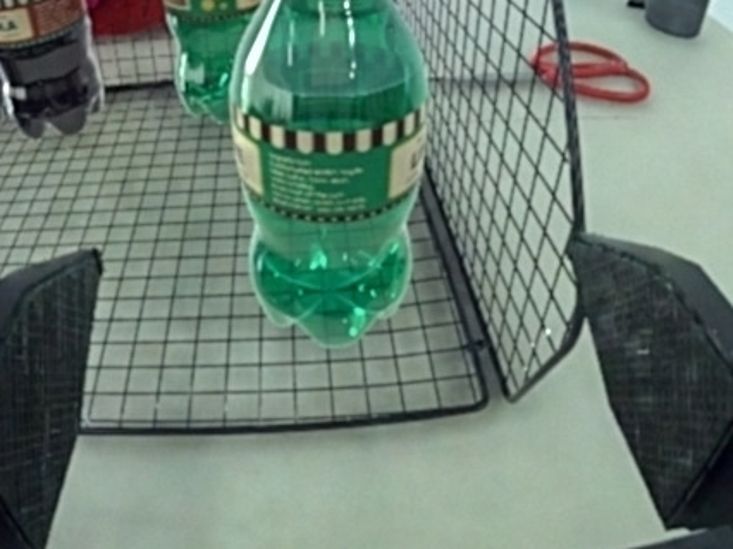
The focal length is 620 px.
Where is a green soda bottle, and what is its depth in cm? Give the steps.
Pixel: (332, 205)
Edge pixels: (234, 144), (426, 140)
Apparent size = sqrt((426 - 234)**2 + (144 - 140)**2) = 192 px
Actual size ~ 5.7 cm
Depth = focal length * actual size / apparent size = 620 * 5.7 / 192 = 18.4 cm
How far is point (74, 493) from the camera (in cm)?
18.9
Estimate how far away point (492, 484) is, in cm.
18.3
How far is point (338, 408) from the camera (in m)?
0.212
